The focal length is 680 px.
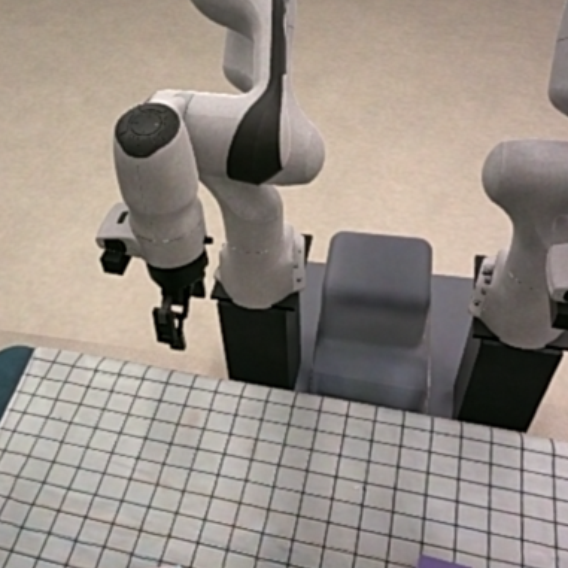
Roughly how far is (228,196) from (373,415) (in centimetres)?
44.4

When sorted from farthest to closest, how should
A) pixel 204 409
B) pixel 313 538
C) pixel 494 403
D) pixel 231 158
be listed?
pixel 494 403 → pixel 204 409 → pixel 313 538 → pixel 231 158

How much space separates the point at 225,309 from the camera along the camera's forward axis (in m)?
1.34

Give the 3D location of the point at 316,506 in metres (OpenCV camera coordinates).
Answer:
(0.049, 0.343, 1.059)

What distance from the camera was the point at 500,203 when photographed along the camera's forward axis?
3.424 feet

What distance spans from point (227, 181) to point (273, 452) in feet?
1.49

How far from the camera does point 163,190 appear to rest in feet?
2.28

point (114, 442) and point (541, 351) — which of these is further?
point (541, 351)

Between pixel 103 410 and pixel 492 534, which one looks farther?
pixel 103 410

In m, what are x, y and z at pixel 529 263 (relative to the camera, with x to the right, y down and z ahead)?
(0.393, -0.034, 1.115)

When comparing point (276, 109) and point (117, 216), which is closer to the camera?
point (276, 109)

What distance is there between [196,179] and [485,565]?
69.6cm

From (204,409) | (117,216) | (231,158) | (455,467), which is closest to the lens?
(231,158)

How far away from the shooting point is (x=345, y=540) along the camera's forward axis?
3.360 feet

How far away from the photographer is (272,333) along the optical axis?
1.37 m

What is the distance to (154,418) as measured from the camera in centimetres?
116.5

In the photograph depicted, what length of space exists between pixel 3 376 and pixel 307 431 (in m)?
0.57

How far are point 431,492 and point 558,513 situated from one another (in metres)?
0.18

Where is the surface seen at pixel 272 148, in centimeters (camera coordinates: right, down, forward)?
(-1.4, -15.0, 74.3)

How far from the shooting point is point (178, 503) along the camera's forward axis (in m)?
1.06

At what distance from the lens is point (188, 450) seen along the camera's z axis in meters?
1.12

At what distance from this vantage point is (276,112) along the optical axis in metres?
0.75

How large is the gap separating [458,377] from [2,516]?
0.97 metres
